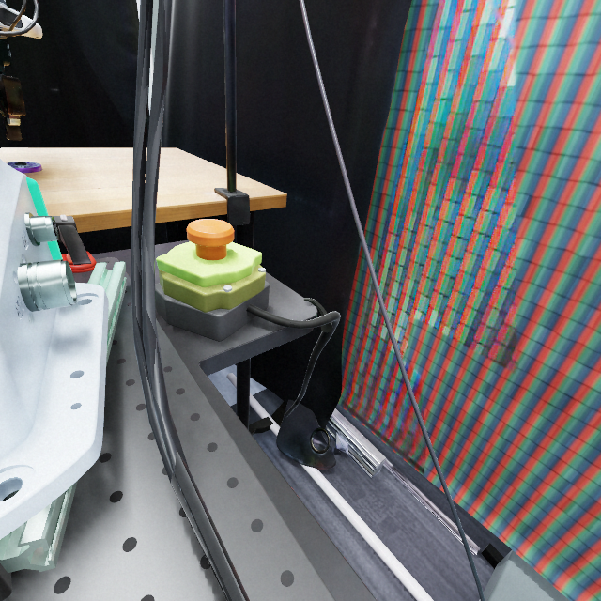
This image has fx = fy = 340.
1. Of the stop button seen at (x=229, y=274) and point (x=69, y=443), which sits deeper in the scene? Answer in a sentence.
The stop button seen at (x=229, y=274) lies farther out.
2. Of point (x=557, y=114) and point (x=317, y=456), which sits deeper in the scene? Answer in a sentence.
Point (x=317, y=456) lies farther out.
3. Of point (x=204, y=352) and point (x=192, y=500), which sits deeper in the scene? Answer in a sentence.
Point (x=204, y=352) lies farther out.
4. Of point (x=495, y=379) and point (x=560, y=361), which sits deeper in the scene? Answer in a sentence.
Point (x=495, y=379) lies farther out.
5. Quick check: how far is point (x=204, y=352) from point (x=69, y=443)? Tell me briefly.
Approximately 15.2 centimeters.
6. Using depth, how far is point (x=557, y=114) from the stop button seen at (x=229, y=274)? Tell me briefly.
Close to 59.0 centimeters.
